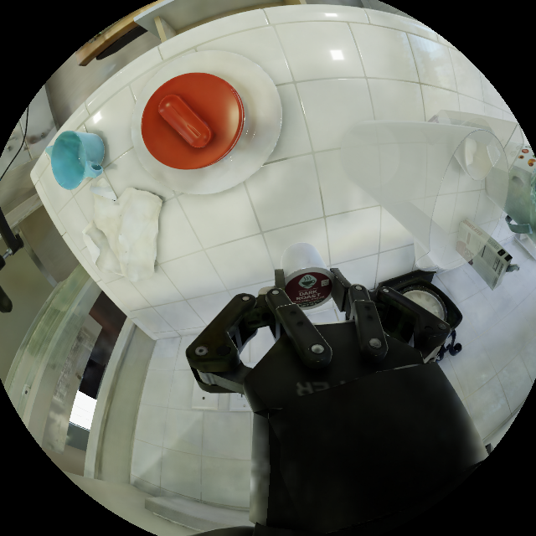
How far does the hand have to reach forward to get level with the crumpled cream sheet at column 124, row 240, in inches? about 5.4 in
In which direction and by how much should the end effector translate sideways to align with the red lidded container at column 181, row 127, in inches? left 4.8 in
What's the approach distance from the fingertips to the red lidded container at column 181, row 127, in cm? about 4.7 cm
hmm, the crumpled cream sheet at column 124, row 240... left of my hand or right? left
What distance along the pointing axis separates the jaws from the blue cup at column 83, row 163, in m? about 0.111 m
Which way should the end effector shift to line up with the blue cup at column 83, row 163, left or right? left
